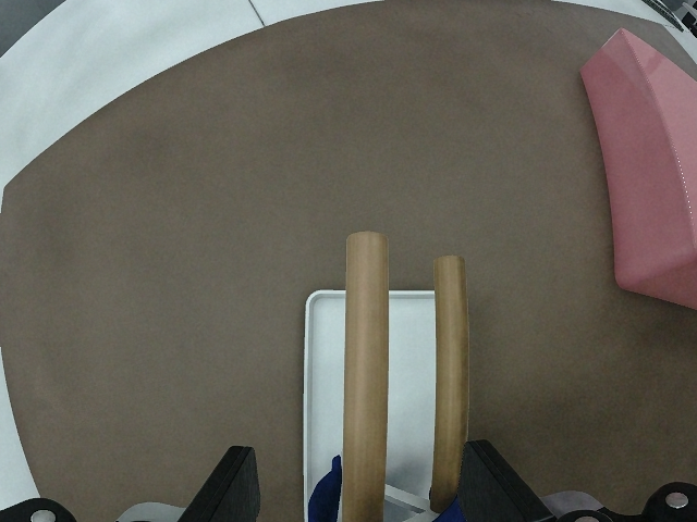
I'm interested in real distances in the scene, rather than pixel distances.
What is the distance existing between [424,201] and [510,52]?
268 millimetres

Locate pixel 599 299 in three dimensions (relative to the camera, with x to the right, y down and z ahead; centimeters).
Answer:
(23.4, 3.6, 23.7)

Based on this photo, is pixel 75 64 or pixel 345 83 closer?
pixel 345 83

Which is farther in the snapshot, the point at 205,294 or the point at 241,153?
the point at 241,153

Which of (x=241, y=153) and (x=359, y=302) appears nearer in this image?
(x=359, y=302)

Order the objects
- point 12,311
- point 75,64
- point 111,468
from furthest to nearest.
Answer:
1. point 75,64
2. point 12,311
3. point 111,468

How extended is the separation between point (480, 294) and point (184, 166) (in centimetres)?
28.8

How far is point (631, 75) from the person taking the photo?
218 millimetres

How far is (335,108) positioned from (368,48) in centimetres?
10.4

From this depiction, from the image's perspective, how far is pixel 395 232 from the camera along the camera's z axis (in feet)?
0.827

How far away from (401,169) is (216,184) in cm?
16.4

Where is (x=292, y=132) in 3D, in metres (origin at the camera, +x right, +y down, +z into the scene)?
(-0.052, -0.119, 0.278)

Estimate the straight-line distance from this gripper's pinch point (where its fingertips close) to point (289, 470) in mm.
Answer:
173

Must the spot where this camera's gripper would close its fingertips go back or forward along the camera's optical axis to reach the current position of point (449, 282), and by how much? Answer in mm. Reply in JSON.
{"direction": "forward", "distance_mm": 60}

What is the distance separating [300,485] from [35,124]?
64.3cm

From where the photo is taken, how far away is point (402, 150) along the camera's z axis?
272 millimetres

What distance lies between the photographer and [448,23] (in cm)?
33.0

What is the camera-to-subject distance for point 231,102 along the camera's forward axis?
0.292 metres

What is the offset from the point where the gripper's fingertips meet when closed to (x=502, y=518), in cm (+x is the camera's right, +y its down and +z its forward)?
(2.7, -0.8, -3.1)

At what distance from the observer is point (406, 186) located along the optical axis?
263mm

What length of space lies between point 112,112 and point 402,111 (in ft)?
1.170

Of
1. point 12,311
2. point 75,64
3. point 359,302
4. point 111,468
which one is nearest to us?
point 359,302

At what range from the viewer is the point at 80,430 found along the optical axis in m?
0.211

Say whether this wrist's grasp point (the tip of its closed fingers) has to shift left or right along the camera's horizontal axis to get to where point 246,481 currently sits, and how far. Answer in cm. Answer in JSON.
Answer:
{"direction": "left", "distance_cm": 2.7}

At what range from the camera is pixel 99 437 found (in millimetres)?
211

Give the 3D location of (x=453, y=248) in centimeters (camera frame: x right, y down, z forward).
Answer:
(8.4, -1.0, 24.9)

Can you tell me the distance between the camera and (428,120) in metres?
0.282
